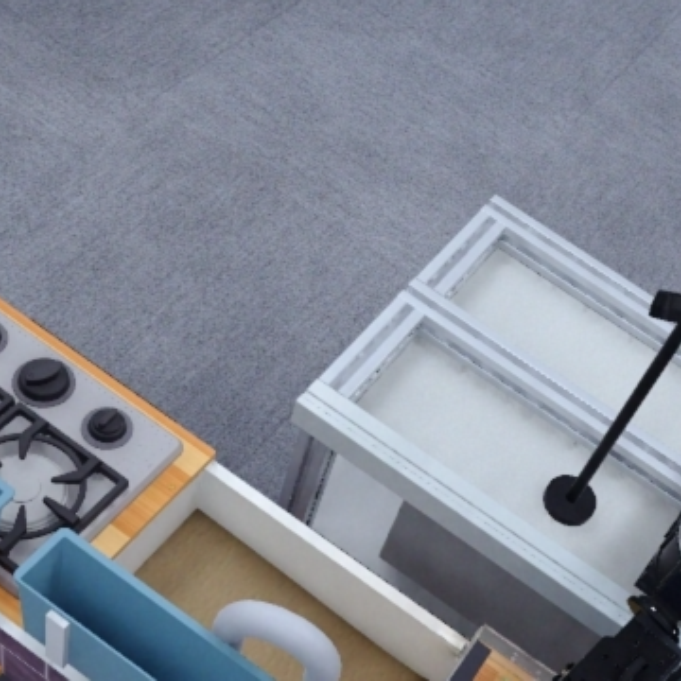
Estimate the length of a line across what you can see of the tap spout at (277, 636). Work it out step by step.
True size: about 10.0 cm
Endpoints: (219, 611), (340, 664)
Apparent size = sqrt((340 - 219)^2 + (664 - 611)^2) = 132 px
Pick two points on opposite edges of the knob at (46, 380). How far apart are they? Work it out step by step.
True size: about 4.8 cm
Endpoints: (17, 380), (69, 380)
Apparent size = 69 - 17 = 52 px
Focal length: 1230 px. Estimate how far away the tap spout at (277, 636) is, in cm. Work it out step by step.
Distance = focal length * true size / apparent size = 1230 * 10.0 / 132 = 93.2 cm
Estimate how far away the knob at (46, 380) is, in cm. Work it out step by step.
Distance = focal length * true size / apparent size = 1230 * 4.8 / 52 = 113.5 cm
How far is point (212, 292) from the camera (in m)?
2.022
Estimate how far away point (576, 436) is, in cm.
142.6
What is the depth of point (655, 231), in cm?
242.6
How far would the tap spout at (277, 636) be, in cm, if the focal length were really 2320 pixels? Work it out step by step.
Distance = focal length * true size / apparent size = 2320 * 10.0 / 132 = 175.8 cm
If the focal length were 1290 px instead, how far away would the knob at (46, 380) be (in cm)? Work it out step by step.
Distance = focal length * true size / apparent size = 1290 * 4.8 / 52 = 119.1 cm
